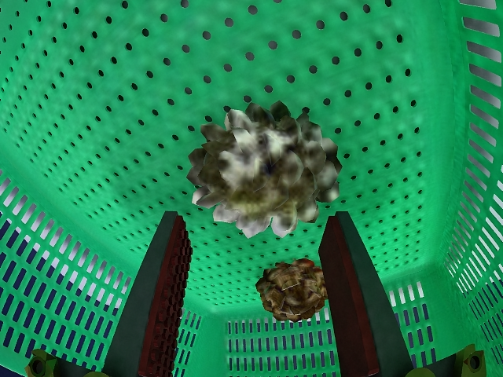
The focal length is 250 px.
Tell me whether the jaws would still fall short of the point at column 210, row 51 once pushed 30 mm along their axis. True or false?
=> false
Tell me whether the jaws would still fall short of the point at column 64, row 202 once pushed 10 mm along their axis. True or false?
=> true
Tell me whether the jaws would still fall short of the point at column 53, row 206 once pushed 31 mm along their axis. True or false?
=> false
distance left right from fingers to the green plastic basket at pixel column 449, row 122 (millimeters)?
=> right: 72 mm
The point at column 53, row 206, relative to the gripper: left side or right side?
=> left
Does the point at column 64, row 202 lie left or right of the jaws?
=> left
